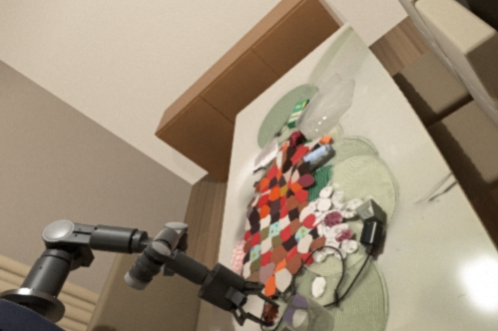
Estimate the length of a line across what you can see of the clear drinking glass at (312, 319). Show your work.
True size: about 13.0 cm
Edges: (285, 306), (333, 330)
Size in pixels = sqrt((333 - 285)^2 + (330 - 306)^2) = 54 px
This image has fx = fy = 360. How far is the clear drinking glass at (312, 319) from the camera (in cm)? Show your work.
Depth = focal length * true size / size in pixels = 360 * 13.0 / 54 = 86.7 cm
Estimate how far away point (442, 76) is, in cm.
161.2
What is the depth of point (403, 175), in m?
1.046
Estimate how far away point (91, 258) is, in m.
1.256
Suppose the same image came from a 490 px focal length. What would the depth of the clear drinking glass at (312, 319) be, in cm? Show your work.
Depth = focal length * true size / size in pixels = 490 * 13.0 / 54 = 118.0 cm
